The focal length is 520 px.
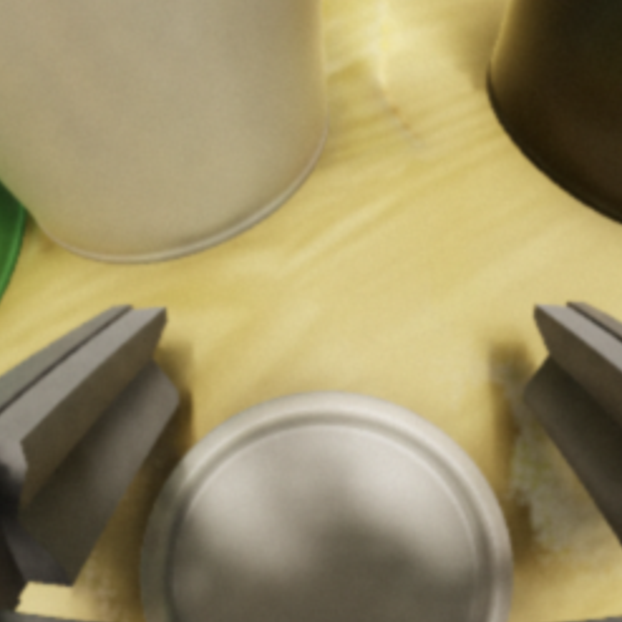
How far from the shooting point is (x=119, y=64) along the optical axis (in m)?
0.081

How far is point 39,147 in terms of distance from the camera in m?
0.095

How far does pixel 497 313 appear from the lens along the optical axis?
0.131 metres

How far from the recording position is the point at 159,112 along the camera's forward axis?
0.095m

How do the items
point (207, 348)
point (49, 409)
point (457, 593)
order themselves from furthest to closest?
point (207, 348) > point (457, 593) > point (49, 409)

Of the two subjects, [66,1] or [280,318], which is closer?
[66,1]

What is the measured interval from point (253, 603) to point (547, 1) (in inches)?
6.51

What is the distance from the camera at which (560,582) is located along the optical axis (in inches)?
4.07

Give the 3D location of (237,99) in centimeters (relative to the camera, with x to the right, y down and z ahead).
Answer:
(-1.5, -4.5, 10.4)

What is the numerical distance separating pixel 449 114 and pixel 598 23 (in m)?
0.064

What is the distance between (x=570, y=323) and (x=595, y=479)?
0.095 feet

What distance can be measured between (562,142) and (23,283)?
0.162m

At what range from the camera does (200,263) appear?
0.463ft

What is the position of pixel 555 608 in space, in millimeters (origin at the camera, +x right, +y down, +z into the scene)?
(60, 69, 101)

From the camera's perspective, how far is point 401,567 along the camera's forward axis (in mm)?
105

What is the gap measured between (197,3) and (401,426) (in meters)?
0.096

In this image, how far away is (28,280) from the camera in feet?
0.472

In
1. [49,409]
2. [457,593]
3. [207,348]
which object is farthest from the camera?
[207,348]

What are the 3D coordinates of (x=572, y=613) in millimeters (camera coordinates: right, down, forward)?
(65, 70, 100)

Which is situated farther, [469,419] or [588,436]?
[469,419]

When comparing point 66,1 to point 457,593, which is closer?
point 66,1

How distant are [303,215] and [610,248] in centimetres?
9.1

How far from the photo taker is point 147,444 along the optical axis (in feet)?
0.283
